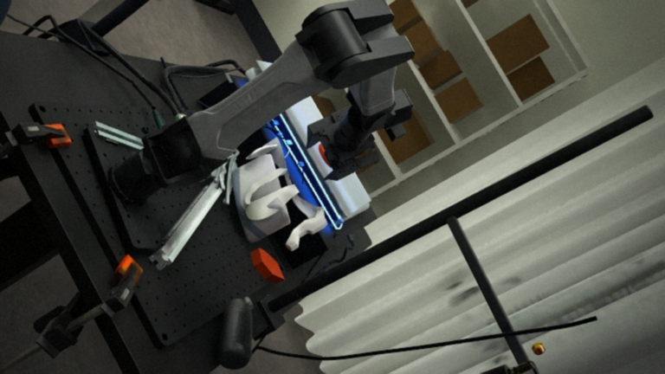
I need to know: is the spot at pixel (325, 314) nearer the camera than the black cable @ (138, 74) is? Reply YES or NO.
NO
Looking at this photo, what's the depth of the spot at pixel (87, 180)? [m] Roughly is fine. Just the number.
0.9
Could you estimate how far the spot at pixel (12, 252) is from the camera? [m] Roughly is fine. Just the number.
0.9
Measure the straight-line distance from the spot at pixel (325, 314) to the black cable @ (138, 74). [m] Roughly is fine. Just the number.
1.8
how far is the spot at pixel (321, 152) from the spot at pixel (12, 252) in real life
[m] Roughly is fine. Just the number.
0.7
Which sits closer to the camera, the spot at pixel (58, 364) or the spot at pixel (40, 115), in this frame?
spot at pixel (40, 115)
From the camera, how far is the spot at pixel (321, 152)? [m] Roughly is fine. Just the number.
1.4
Has the spot at pixel (329, 372) got more than 2.1 metres of space between it and the camera? Reply YES or NO.
YES
